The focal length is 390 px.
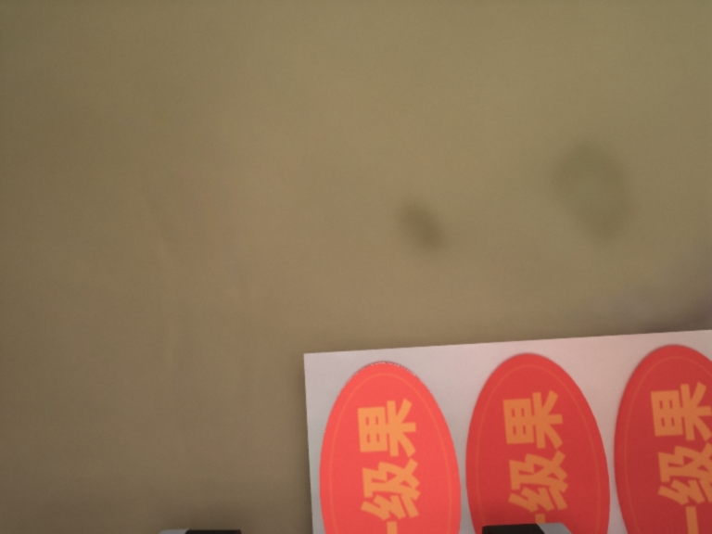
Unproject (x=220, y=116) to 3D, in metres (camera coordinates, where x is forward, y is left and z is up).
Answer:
(0.103, 0.036, 0.040)

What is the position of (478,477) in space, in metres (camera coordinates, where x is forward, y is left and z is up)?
(0.092, -0.029, -0.050)

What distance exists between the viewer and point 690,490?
0.091 m

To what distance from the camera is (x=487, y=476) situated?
0.303 ft

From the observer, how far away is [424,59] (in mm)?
102

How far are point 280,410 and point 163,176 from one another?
0.223ft

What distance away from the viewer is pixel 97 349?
100 mm

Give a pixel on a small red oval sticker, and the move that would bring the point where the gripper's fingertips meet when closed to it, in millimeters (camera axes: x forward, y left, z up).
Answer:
(383, 475), offset (16, -5, 8)

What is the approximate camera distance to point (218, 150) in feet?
0.335

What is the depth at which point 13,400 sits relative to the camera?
100 mm

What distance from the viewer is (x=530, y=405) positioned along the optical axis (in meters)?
0.093

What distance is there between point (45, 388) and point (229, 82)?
9.3 cm

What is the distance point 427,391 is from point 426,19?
0.096 metres

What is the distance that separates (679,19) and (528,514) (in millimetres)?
131

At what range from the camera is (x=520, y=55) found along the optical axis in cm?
10.2
